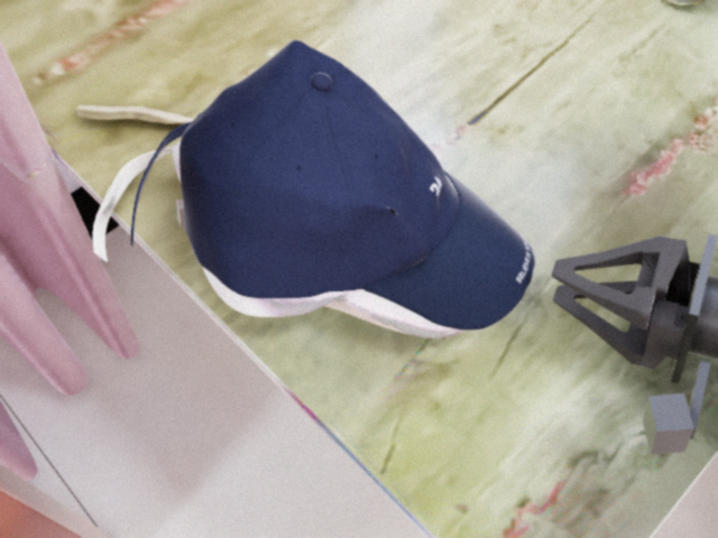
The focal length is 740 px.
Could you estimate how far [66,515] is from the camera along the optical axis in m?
0.783

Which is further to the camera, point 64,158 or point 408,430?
point 64,158

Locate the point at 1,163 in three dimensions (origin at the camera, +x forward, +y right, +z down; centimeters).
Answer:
(68.3, -33.0, -9.8)

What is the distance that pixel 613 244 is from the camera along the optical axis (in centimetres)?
64.7

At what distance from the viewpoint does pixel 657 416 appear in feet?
1.541

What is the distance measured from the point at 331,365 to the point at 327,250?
11.3 cm

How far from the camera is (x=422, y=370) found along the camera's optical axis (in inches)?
23.07

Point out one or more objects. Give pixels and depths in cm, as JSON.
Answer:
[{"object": "white cap", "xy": [406, 317], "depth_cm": 55.1}, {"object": "navy blue cap", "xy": [251, 172], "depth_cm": 49.7}]

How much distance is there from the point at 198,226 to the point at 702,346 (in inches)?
14.31

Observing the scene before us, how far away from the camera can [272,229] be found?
50.5 centimetres

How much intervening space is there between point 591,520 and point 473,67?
438mm

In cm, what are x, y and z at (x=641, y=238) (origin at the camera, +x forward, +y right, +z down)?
(65.2, 24.9, -2.7)

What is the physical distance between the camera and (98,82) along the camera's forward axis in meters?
0.713

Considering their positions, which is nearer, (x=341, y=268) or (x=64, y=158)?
(x=341, y=268)

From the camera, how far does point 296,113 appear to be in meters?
0.499

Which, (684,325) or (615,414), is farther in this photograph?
(615,414)

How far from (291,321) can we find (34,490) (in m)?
0.325

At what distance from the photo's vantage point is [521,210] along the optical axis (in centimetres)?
66.1
